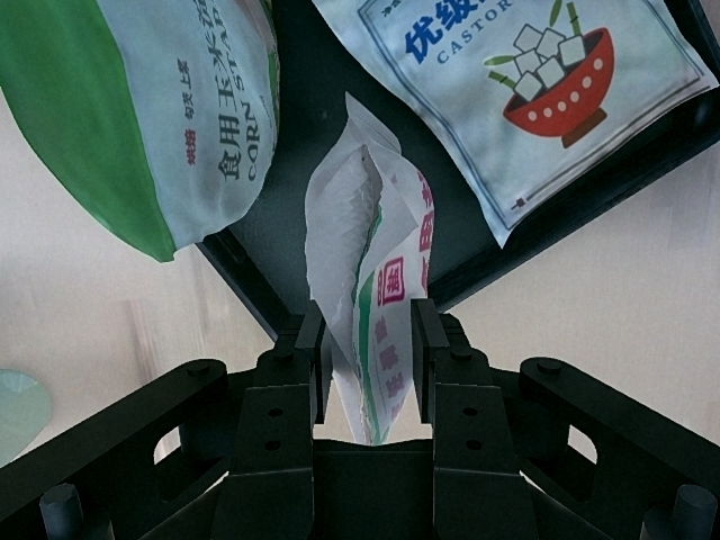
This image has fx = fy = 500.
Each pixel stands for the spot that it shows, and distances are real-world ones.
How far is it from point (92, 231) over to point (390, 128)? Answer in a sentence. They're about 19.4 centimetres apart.
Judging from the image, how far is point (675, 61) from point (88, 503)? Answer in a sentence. I get 27.8 centimetres.
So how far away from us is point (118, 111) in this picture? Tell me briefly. About 12.8 centimetres from the camera.
